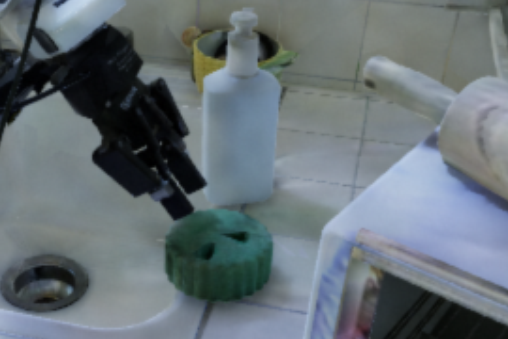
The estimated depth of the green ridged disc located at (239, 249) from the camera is 738 millimetres.
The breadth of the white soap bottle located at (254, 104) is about 75 millimetres.
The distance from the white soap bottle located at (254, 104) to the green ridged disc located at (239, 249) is 161 millimetres.
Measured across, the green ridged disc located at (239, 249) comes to 97 millimetres.
